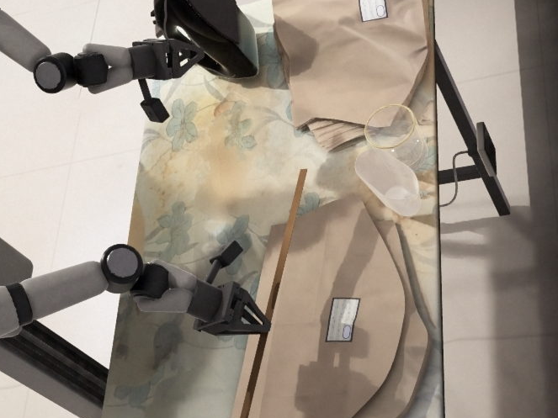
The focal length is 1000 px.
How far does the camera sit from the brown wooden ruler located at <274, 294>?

5 ft

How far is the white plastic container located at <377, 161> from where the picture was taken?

6 ft

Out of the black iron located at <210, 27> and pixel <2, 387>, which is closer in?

The black iron located at <210, 27>

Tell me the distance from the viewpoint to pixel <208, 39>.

6 ft

